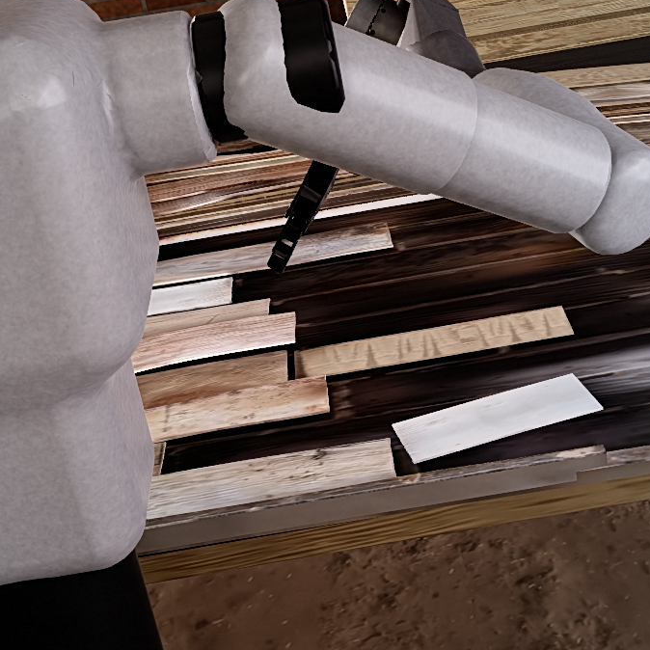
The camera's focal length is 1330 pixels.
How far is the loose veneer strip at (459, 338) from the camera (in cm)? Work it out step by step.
Physical span ≈ 29.4 cm
Endpoints: (295, 366), (567, 320)
Span in the image = sqrt((567 - 295)^2 + (366 - 320)^2) = 276 px
Depth = focal length * physical span / span in the image = 1330 * 29.4 / 276 = 141.7 cm
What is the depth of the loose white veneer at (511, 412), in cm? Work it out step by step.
Physical span ≈ 18.8 cm
Endpoints: (402, 444), (588, 390)
Span in the image = sqrt((588 - 402)^2 + (444 - 390)^2) = 194 px
Depth = focal length * physical span / span in the image = 1330 * 18.8 / 194 = 128.9 cm
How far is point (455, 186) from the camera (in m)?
0.910
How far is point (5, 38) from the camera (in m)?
0.765
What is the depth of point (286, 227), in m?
1.314
